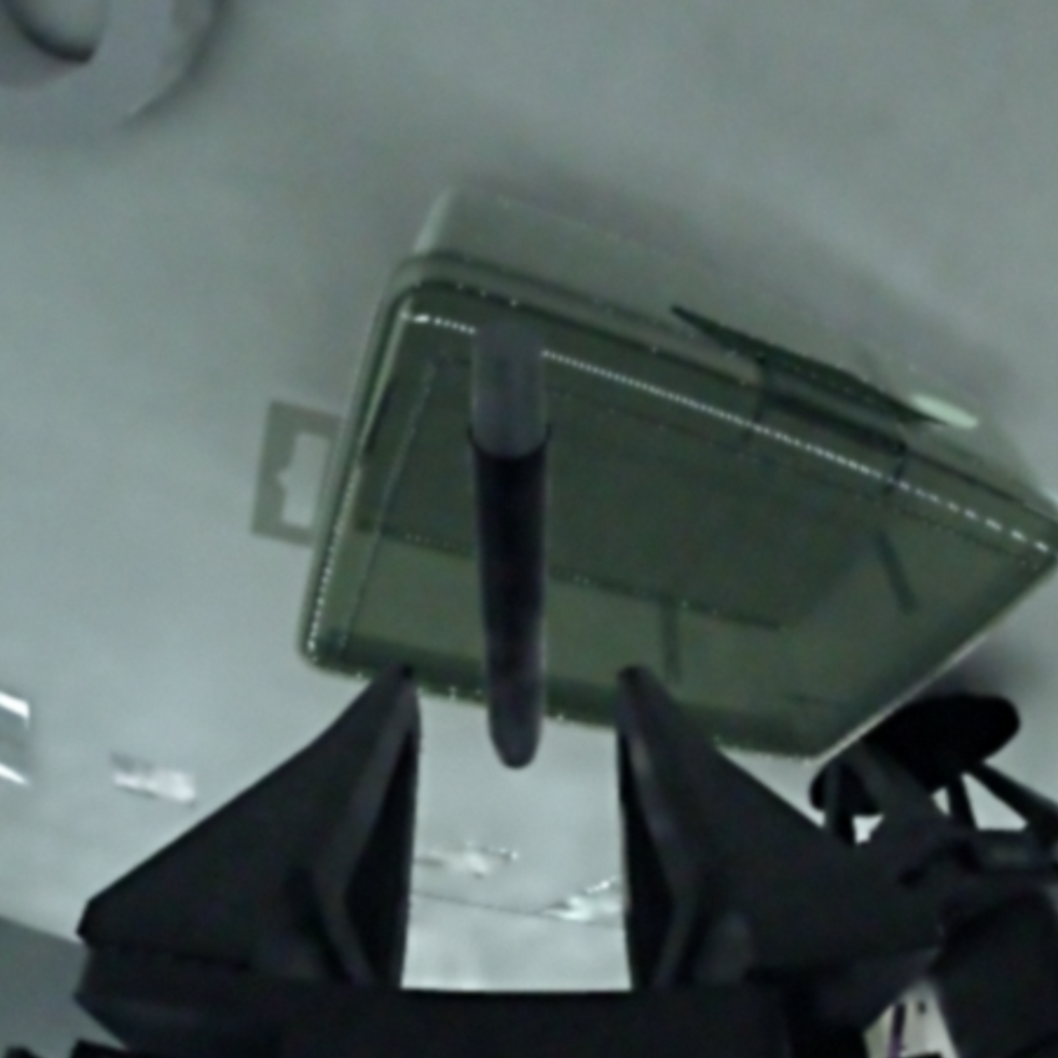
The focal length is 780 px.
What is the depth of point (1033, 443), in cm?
19.9
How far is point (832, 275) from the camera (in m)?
0.16
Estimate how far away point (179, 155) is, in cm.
14.1
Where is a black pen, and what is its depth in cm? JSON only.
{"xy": [516, 502], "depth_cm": 12.2}
